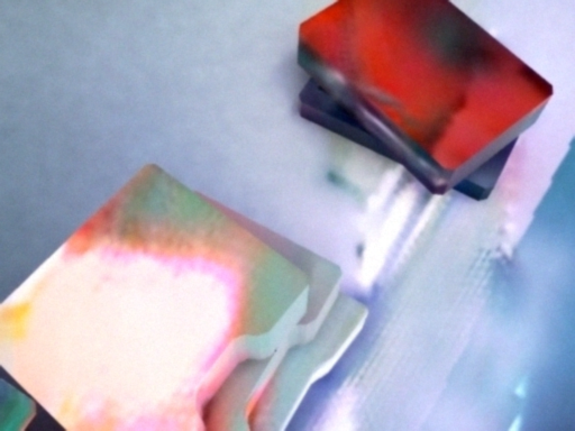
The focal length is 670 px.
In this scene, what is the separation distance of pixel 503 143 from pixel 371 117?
10.6cm

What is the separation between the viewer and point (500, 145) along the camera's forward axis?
523 mm

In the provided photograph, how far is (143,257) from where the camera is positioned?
0.37 metres

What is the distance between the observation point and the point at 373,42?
53.3 centimetres

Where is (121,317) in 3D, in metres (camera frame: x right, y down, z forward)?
(-0.087, 0.053, 0.351)

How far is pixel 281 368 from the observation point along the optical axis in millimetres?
427

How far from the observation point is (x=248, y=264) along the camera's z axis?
0.36 meters

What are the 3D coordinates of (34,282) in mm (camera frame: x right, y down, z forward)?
(-136, 36, 359)

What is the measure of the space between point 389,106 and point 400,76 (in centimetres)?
3.0

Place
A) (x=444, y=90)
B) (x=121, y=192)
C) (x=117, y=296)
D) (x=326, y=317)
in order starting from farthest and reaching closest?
(x=444, y=90) → (x=326, y=317) → (x=121, y=192) → (x=117, y=296)

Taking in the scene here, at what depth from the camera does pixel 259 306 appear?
35.4 centimetres

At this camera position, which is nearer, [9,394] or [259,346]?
[9,394]

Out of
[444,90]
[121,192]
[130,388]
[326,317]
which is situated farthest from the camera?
[444,90]

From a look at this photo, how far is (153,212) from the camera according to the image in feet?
1.24

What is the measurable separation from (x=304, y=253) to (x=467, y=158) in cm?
15.2

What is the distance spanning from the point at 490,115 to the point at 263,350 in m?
0.26

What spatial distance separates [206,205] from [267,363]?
0.321 ft

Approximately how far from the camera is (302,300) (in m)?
0.37

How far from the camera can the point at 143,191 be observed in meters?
0.39

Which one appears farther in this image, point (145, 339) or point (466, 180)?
point (466, 180)

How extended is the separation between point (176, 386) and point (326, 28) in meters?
0.32

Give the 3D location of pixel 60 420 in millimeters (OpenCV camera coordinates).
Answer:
(-111, 100, 327)

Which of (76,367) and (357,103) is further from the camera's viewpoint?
(357,103)
